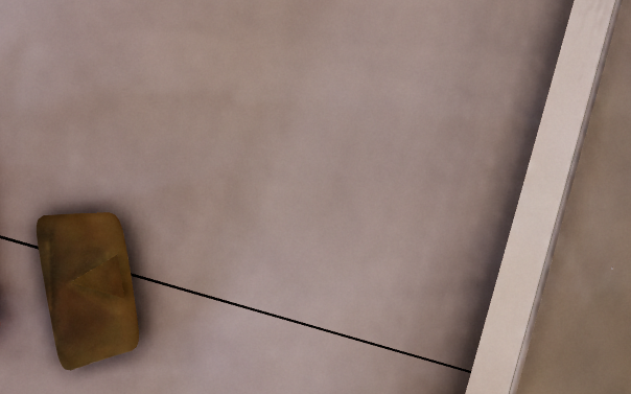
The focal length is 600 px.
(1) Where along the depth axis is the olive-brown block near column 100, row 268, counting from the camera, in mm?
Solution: approx. 257 mm
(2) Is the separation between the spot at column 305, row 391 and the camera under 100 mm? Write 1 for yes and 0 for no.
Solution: 0
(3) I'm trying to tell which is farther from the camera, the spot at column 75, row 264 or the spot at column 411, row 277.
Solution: the spot at column 411, row 277
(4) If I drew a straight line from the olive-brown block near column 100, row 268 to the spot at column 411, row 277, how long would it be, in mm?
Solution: approx. 152 mm
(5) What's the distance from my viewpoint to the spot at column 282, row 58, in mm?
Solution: approx. 290 mm
